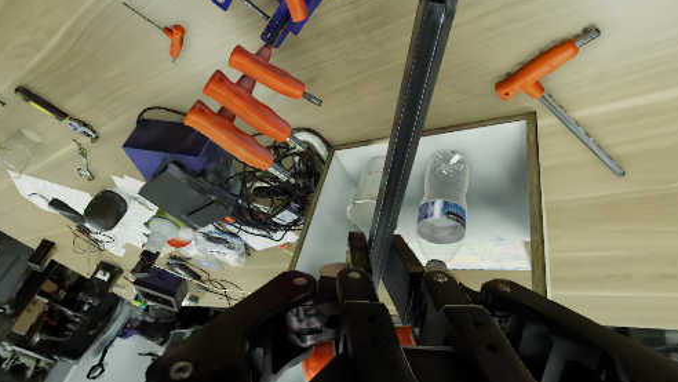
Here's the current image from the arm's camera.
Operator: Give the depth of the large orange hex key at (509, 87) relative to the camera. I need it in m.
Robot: 0.500
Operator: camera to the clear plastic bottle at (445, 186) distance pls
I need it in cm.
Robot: 56.1
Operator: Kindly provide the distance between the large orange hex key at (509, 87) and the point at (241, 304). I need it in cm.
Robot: 48.6
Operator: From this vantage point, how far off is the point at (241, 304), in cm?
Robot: 10.4
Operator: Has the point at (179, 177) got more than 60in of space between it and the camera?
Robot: No.
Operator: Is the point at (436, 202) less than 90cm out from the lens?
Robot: Yes.
